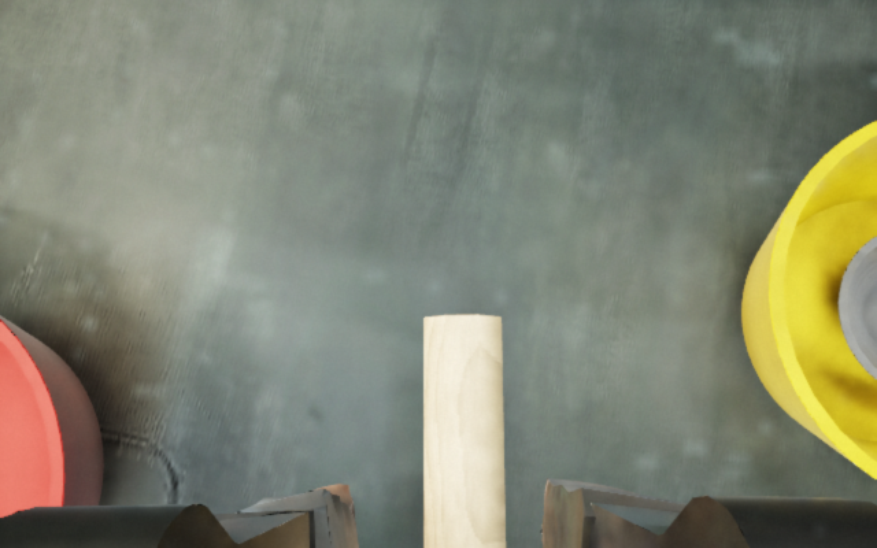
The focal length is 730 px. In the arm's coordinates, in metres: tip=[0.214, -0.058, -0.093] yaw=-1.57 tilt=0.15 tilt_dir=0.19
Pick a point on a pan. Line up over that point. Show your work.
Pan: pixel (470, 484)
Spot straight below the gripper: (450, 512)
Offset right in the picture ≈ 0.004 m
Offset up in the picture ≈ 0.006 m
Picture right, in the arm's axes = (cos(yaw), sin(yaw)) = (cos(-1.57), sin(-1.57)) = (0.001, -1.000)
Picture up, in the arm's axes = (-sin(yaw), cos(yaw)) = (1.000, 0.001)
Move = offset right · picture right + offset up · picture up = 0.004 · (0.001, -1.000) + 0.006 · (1.000, 0.001) = (0.006, -0.004) m
New position = tip + move = (0.214, -0.058) + (0.006, -0.004) = (0.220, -0.062) m
Distance to move = √(0.006² + (-0.004)²) = 0.007 m
Lined up before moving (within 0.02 m)? 0.007 < 0.02, so yes
